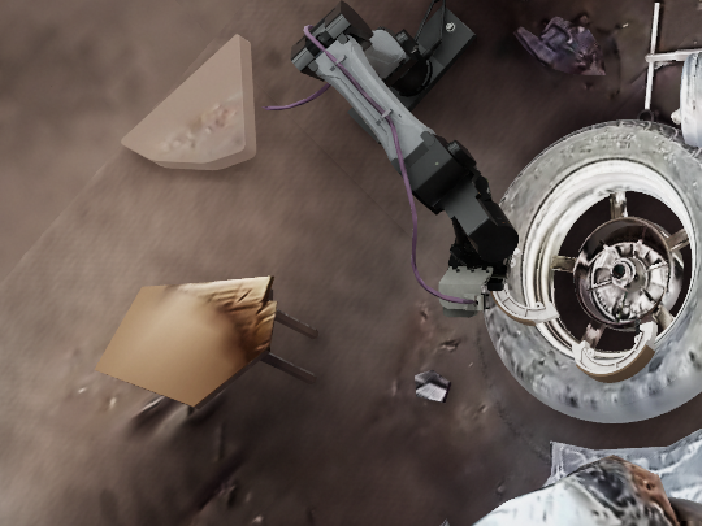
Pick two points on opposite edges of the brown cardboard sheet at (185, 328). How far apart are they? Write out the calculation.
Real span: about 17.5 cm
Edge pixels: (182, 284), (192, 406)
Apparent span = sqrt((192 - 182)^2 + (406 - 284)^2) = 122 px
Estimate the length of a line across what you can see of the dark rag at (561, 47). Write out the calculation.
Real span: about 7.0 cm
Edge pixels: (553, 68), (572, 23)
Apparent span = sqrt((572 - 553)^2 + (68 - 23)^2) = 49 px
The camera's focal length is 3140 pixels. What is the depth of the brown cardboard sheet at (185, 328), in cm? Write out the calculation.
Depth = focal length * real span / apparent span = 3140 * 17.5 / 122 = 450.4 cm
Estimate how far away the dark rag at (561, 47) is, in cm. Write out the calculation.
Depth = focal length * real span / apparent span = 3140 * 7.0 / 49 = 448.6 cm
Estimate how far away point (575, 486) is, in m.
3.782
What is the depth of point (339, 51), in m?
4.044
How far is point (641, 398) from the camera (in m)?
4.114
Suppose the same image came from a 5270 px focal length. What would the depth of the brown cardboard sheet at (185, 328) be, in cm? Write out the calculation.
Depth = focal length * real span / apparent span = 5270 * 17.5 / 122 = 755.9 cm
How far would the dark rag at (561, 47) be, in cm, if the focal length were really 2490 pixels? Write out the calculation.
Depth = focal length * real span / apparent span = 2490 * 7.0 / 49 = 355.7 cm
